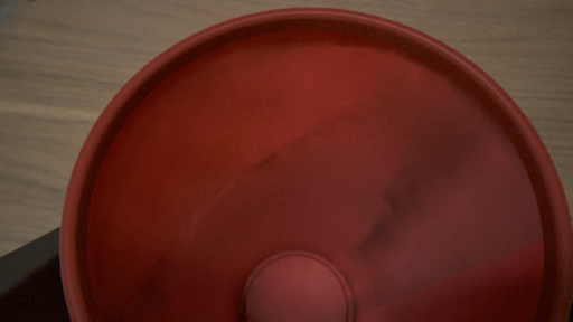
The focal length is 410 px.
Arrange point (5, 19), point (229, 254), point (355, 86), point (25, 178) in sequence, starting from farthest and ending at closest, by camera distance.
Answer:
point (5, 19) → point (25, 178) → point (229, 254) → point (355, 86)

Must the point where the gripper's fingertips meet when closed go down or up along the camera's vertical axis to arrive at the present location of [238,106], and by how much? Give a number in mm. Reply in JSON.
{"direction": "up", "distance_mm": 28}

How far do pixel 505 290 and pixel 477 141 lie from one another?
27mm

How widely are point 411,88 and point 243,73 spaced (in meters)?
0.036

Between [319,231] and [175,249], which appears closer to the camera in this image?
[175,249]

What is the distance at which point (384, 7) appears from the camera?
26.6 centimetres

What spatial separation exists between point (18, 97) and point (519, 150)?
0.256 meters

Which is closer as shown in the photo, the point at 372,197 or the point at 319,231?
the point at 372,197

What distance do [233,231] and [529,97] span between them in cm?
19.0

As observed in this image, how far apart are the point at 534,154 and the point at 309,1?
23.0 centimetres

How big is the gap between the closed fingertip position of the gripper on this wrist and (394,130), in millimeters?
31

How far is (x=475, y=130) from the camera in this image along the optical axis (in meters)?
0.078

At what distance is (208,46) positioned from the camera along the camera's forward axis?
7.6 cm

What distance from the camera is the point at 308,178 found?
13.4 centimetres

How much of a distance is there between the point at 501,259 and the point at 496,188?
0.013 m

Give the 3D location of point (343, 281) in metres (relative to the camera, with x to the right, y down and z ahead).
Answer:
(0.026, 0.055, 0.189)

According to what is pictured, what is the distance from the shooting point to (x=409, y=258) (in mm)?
119

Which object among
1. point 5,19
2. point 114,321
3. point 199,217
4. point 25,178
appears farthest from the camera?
point 5,19

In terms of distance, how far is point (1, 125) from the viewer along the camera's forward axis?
0.226 meters

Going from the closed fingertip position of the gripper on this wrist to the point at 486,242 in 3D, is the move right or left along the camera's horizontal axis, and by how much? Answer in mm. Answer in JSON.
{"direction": "right", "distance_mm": 34}

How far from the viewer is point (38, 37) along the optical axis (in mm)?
255

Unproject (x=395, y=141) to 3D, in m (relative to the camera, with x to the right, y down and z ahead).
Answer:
(0.027, -0.005, 0.101)

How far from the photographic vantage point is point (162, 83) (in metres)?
0.077

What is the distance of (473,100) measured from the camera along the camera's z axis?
2.97 inches

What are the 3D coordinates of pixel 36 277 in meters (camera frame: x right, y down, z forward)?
(-0.040, 0.019, 0.066)

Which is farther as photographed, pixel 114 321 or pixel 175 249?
pixel 175 249

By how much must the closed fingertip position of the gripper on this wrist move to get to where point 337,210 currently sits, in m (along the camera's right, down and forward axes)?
(0.013, 0.002, 0.052)
